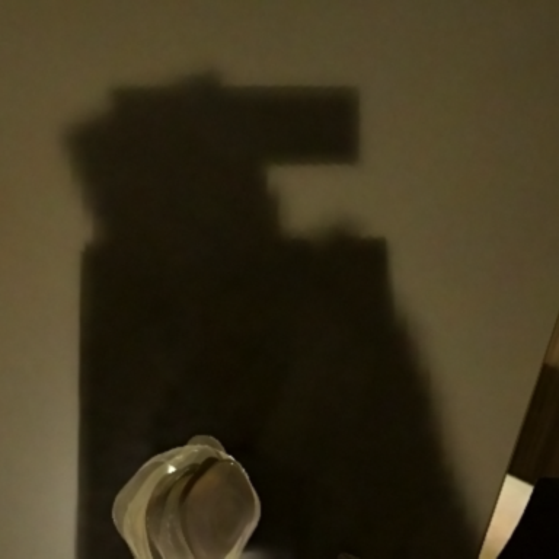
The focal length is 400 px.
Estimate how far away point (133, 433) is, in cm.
14.8
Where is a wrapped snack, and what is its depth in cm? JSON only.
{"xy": [163, 498], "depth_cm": 11.9}
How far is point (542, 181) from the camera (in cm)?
17.6
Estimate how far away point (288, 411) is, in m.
0.154
